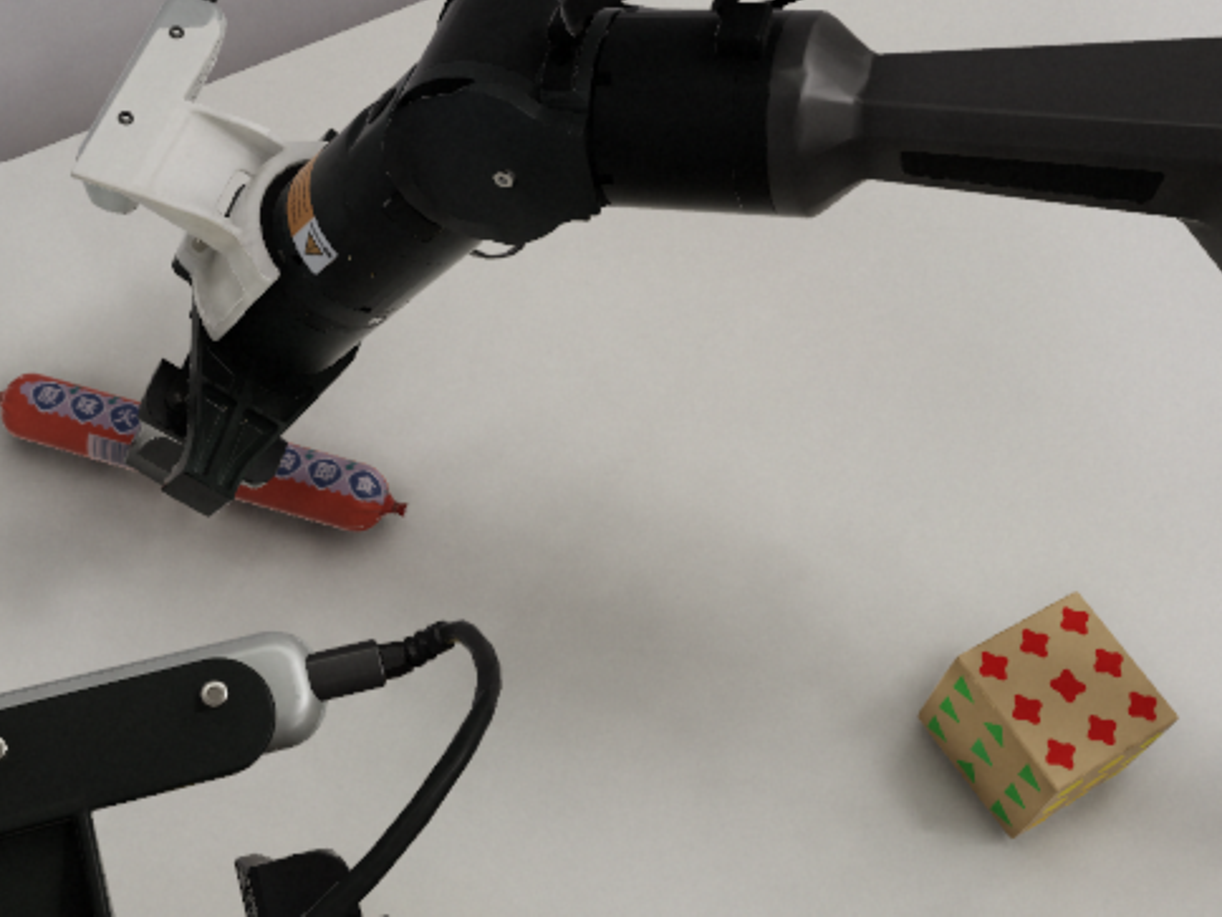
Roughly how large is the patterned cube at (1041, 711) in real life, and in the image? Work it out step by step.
True size: about 7.5 cm
Endpoints: (962, 773), (1123, 649)
Size in pixels = sqrt((1123 - 962)^2 + (773 - 649)^2) = 203 px
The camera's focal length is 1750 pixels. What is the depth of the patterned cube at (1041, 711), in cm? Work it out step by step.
Distance from the camera = focal length * true size / size in pixels = 1750 * 7.5 / 203 = 64.7 cm
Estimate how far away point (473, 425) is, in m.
0.742
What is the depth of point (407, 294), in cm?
57.5
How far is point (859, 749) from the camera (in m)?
0.667
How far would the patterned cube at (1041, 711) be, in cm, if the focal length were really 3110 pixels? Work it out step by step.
Distance from the camera = focal length * true size / size in pixels = 3110 * 7.5 / 203 = 114.9 cm
